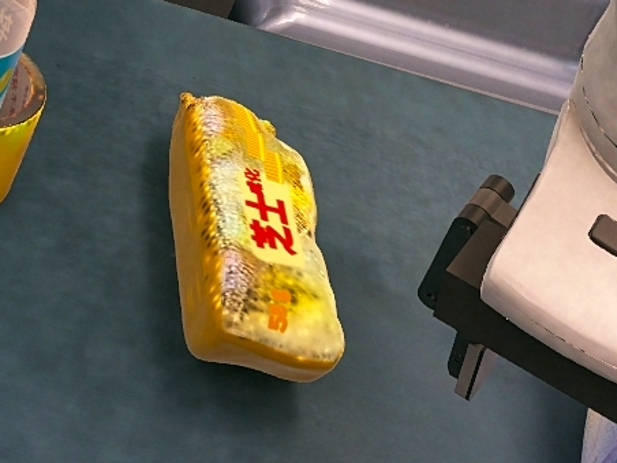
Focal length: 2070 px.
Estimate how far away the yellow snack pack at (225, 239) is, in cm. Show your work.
True span: about 6.4 cm
Edge pixels: (174, 245), (315, 229)
Apparent span = sqrt((315 - 174)^2 + (245 - 229)^2) = 142 px
Distance = focal length * true span / apparent span = 2070 * 6.4 / 142 = 93.3 cm
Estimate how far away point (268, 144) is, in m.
0.970
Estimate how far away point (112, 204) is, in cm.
97.2
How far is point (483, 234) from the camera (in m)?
0.646
